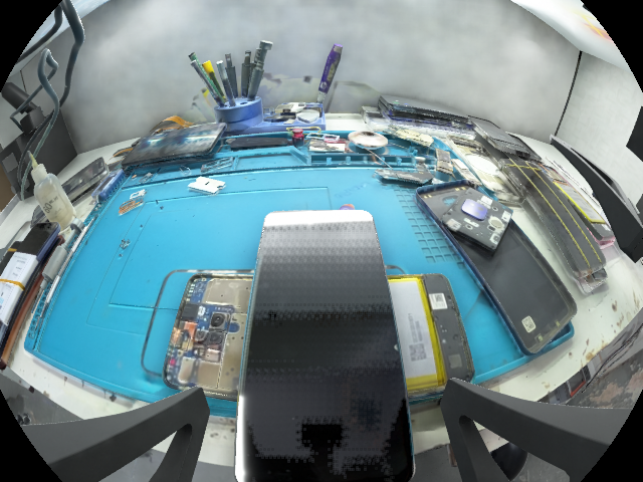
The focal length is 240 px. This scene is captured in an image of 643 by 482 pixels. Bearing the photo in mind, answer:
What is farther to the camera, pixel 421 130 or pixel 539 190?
pixel 421 130

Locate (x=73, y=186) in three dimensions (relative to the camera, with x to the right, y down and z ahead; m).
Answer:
(-0.347, -0.077, 0.209)

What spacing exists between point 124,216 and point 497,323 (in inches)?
13.47

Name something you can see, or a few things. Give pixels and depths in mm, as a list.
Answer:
- black screen [331,323]: 114 mm
- dark grey phone back cover [542,293]: 132 mm
- translucent bottle [51,192]: 150 mm
- purple glue tube [324,89]: 311 mm

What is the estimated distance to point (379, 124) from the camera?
318 mm

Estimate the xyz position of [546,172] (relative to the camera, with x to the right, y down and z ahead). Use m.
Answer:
(0.347, -0.106, 0.252)

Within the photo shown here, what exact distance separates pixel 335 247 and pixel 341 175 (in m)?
0.114

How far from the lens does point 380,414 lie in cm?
8.4

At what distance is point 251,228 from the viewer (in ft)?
0.604

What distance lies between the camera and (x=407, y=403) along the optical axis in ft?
0.283

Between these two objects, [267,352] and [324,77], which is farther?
[324,77]

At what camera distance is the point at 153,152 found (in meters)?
0.257

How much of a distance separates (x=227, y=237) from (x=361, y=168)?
0.154m

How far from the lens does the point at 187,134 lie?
278 millimetres

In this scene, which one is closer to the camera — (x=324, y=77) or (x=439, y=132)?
(x=324, y=77)

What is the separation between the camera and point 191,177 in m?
0.236

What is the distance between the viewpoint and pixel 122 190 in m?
0.232

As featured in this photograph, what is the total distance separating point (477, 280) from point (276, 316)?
14.1 cm
